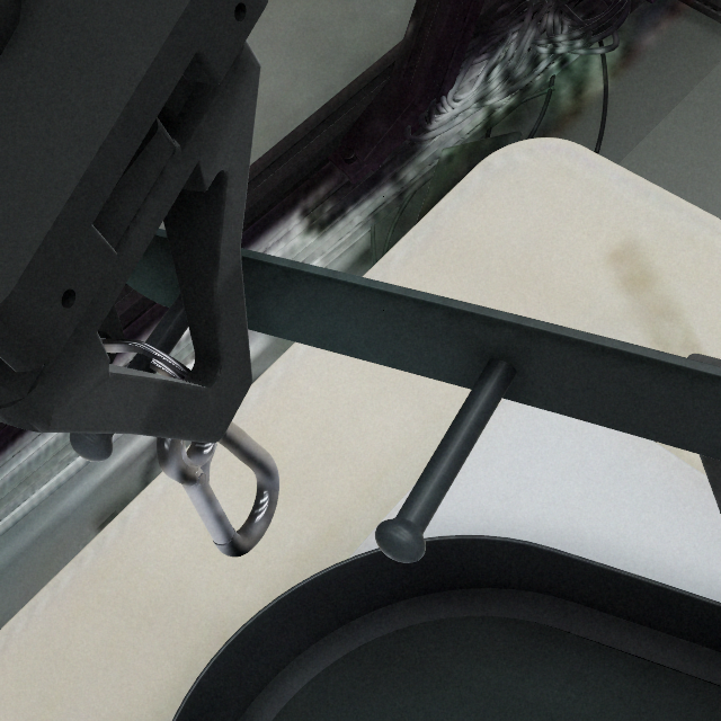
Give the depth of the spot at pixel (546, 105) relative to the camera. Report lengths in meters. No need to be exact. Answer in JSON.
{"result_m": 1.4}
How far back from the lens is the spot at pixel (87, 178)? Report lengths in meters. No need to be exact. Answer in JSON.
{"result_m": 0.2}
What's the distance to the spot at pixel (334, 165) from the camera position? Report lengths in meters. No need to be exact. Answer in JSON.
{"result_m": 1.4}
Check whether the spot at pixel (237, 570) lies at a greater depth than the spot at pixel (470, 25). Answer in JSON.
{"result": false}
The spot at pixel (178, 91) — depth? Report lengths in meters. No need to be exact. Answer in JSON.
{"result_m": 0.2}
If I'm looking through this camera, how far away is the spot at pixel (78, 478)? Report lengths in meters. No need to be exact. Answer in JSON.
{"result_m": 1.4}
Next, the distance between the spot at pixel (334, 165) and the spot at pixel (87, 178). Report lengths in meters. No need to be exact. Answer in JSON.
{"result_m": 1.2}
